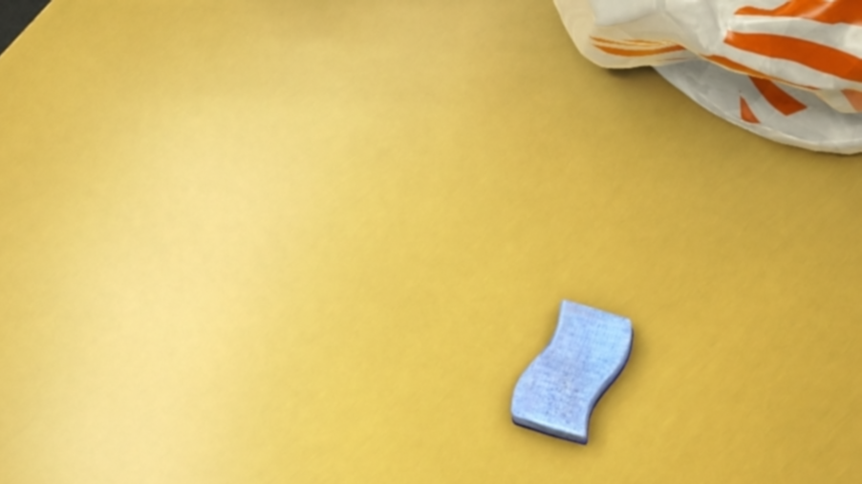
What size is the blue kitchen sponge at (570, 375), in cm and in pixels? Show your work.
Actual size ≈ 11.3 cm
Endpoints: (542, 433), (602, 311)
Size in the image = √((602 − 542)² + (433 − 311)²) = 136 px
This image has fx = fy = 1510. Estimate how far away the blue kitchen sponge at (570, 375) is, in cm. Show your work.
Depth = focal length × actual size / size in the image = 1510 × 11.3 / 136 = 125.5 cm
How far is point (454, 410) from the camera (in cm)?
124.1
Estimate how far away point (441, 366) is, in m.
1.26
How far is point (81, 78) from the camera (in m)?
1.46
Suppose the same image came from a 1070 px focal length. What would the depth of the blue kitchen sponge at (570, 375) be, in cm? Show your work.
Depth = focal length × actual size / size in the image = 1070 × 11.3 / 136 = 88.9 cm
